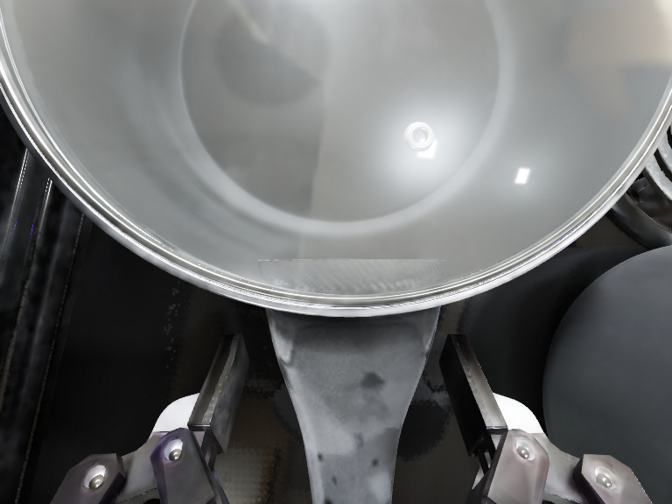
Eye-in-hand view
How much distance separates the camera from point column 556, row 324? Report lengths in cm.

It's 18.0cm away.

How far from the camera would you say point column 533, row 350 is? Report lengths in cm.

Its depth is about 17.9cm.

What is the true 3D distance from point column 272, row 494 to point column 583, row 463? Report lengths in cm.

Best guess: 16.9cm.

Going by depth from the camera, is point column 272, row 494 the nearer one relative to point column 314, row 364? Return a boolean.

false

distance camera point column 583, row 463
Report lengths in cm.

7.8cm or so.

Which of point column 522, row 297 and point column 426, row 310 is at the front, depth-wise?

Point column 426, row 310 is closest.

